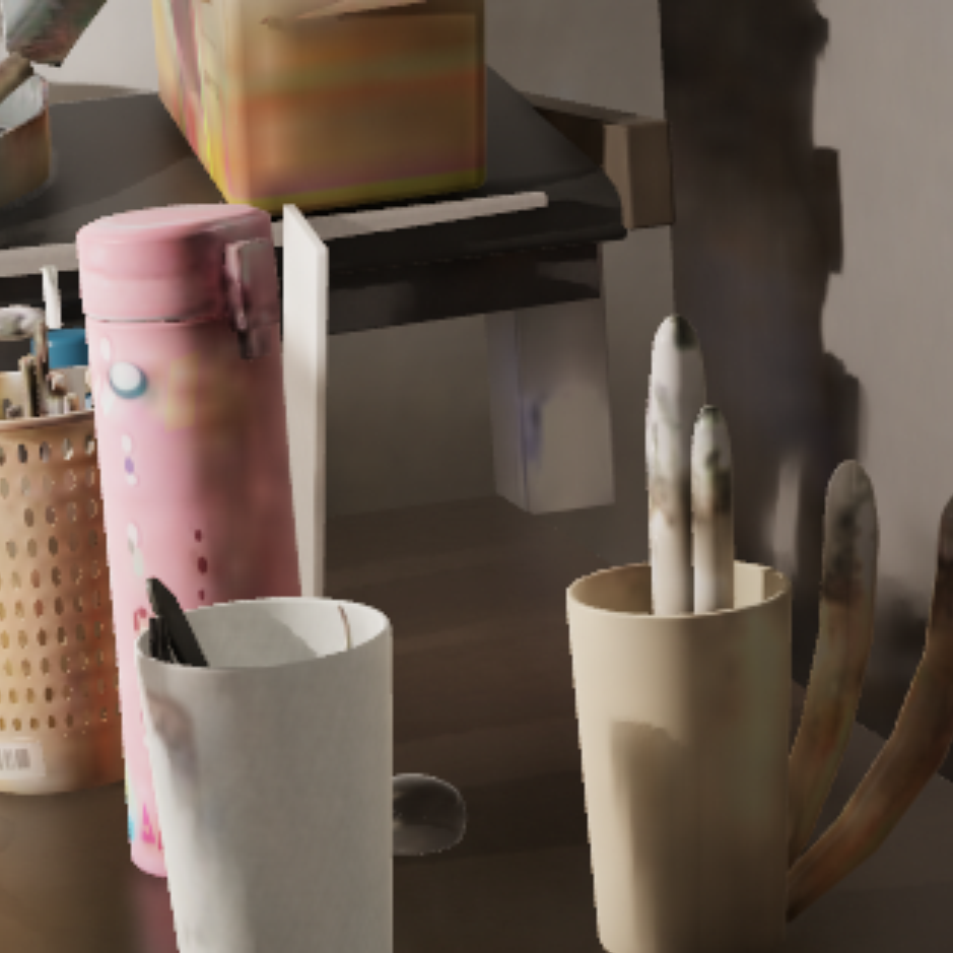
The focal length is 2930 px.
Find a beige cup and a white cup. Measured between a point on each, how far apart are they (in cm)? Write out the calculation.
Beige cup: at (713, 692), depth ~ 84.7 cm
White cup: at (305, 832), depth ~ 81.0 cm
Difference in the image plane ~ 12.6 cm
Depth difference = 84.7 - 81.0 = 3.7 cm
Straight-line distance = sqrt(difference in the image plane**2 + depth difference**2) = sqrt(12.6**2 + 3.7**2) = 13.1 cm
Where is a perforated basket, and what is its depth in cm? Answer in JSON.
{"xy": [38, 723], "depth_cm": 109.0}
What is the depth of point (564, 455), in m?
1.459
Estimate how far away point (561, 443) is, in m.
1.457
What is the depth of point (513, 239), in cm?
125.9
